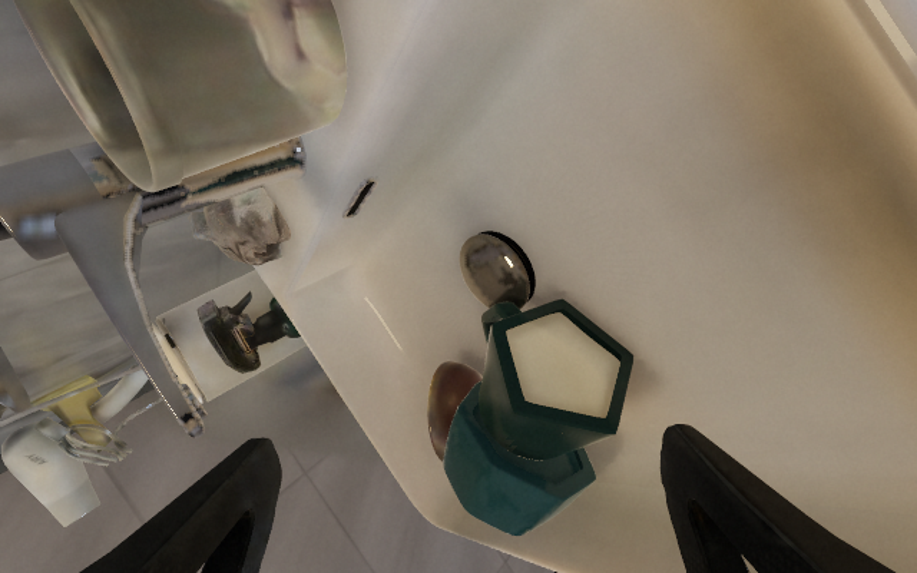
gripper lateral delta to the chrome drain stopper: Right: 1.6 cm
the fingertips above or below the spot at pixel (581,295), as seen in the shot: Below
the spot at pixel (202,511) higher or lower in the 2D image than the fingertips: Lower
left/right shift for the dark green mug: Right: 5.6 cm
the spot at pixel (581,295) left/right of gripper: Right
